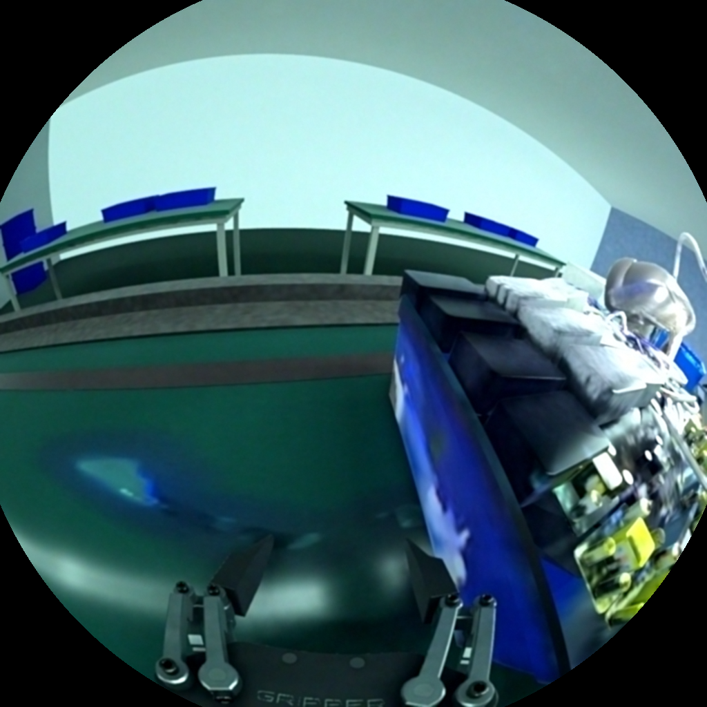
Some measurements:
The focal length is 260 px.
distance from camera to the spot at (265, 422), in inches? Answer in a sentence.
From where the picture was taken, the spot at (265, 422) is about 8.8 in away.
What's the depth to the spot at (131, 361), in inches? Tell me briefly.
The spot at (131, 361) sits 9.8 in from the camera.
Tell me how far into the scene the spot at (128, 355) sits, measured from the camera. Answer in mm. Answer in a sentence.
The range from the camera to the spot at (128, 355) is 255 mm.
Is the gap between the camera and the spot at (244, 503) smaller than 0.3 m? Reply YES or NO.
YES
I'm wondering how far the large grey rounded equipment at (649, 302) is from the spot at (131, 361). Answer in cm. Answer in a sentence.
The spot at (131, 361) and the large grey rounded equipment at (649, 302) sit about 88.7 cm from each other.
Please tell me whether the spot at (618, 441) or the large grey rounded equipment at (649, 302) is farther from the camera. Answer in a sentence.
Comparing the large grey rounded equipment at (649, 302) and the spot at (618, 441), the more distant object is the large grey rounded equipment at (649, 302).
